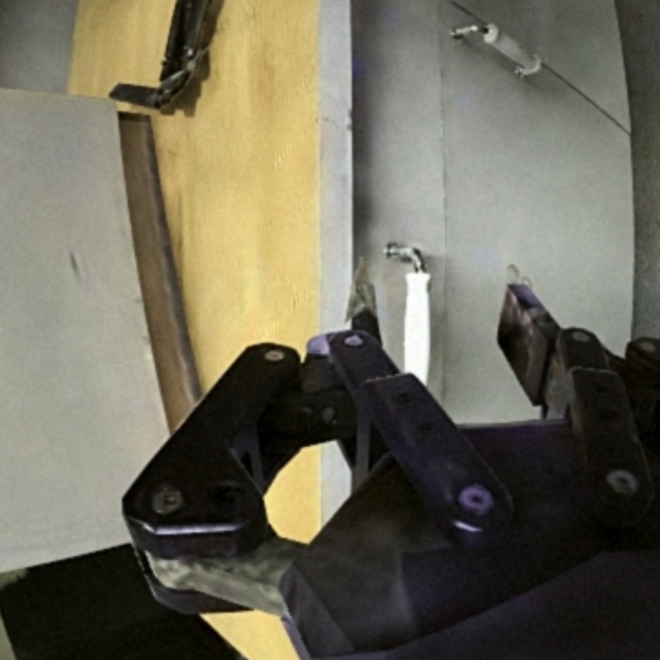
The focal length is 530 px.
Relative to the camera, the point at [183, 555] sits at a depth of 7.7 cm.
The direct distance between the point at [51, 177] and the point at [524, 141] works out to 46.6 cm.
Subtracting the depth of the point at [163, 546] from that of the point at [22, 420] gives 23.4 cm.
The depth at the point at [35, 170] is 36.2 cm.
Of the point at [524, 141] and the point at [267, 223], the shallower in depth is the point at [267, 223].
